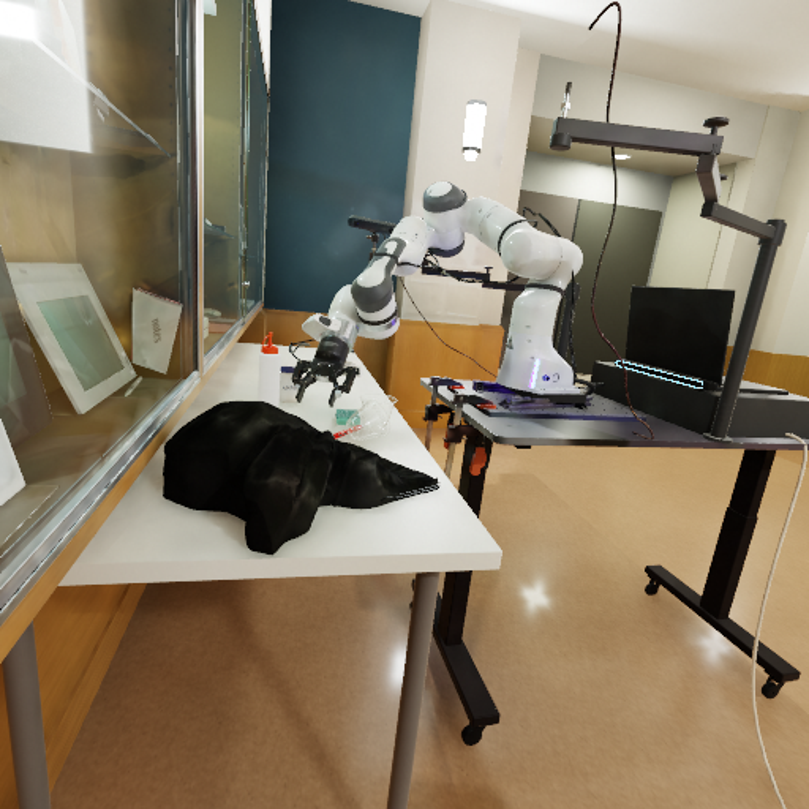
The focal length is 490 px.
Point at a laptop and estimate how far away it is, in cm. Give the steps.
Pixel: (683, 318)
Edge pixels: (672, 380), (683, 287)
Apparent size = √((683 − 672)² + (380 − 287)²) = 94 px
Actual size ≈ 24.6 cm
Depth = focal length × actual size ÷ apparent size = 490 × 24.6 ÷ 94 = 128.2 cm
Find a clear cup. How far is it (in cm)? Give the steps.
Pixel: (373, 413)
Edge pixels: (354, 440), (385, 409)
Apparent size = √((385 − 354)² + (440 − 409)²) = 44 px
Actual size ≈ 10.1 cm
Depth = focal length × actual size ÷ apparent size = 490 × 10.1 ÷ 44 = 112.5 cm
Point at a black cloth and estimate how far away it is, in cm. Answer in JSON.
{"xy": [203, 463], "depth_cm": 71.9}
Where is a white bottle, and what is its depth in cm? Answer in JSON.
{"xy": [272, 394], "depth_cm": 124.5}
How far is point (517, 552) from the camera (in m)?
2.227
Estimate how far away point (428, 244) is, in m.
1.382
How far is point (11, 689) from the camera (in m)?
0.693
